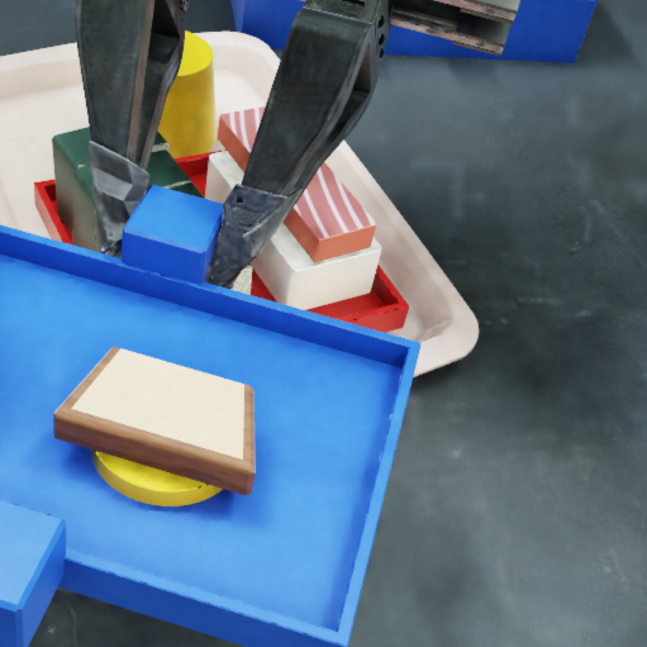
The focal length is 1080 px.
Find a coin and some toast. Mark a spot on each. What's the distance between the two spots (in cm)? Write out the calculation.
Coin: pixel (176, 493), depth ≈ 25.1 cm
Toast: pixel (109, 409), depth ≈ 25.3 cm
Difference in the image plane ≈ 2.5 cm
Depth difference = 25.3 - 25.1 = 0.2 cm
Total distance = √(difference in the image plane² + depth difference²) = √(2.5² + 0.2²) = 2.5 cm
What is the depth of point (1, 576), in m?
0.212
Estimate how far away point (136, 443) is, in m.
0.249
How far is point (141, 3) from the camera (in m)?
0.285
